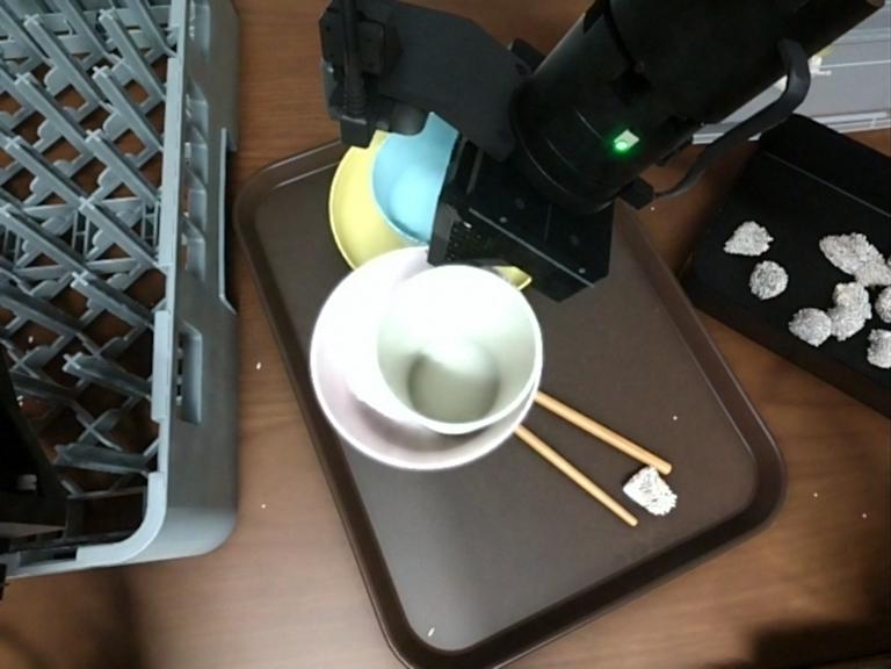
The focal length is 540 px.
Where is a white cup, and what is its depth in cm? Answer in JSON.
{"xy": [464, 318], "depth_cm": 29.4}
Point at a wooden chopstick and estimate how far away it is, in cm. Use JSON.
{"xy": [591, 426], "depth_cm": 38.8}
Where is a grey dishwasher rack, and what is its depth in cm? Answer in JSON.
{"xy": [208, 50], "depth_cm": 42.8}
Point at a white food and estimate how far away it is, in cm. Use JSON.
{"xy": [854, 297], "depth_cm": 42.1}
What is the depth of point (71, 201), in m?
0.420
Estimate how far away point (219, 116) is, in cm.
43.3
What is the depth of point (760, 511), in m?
0.372
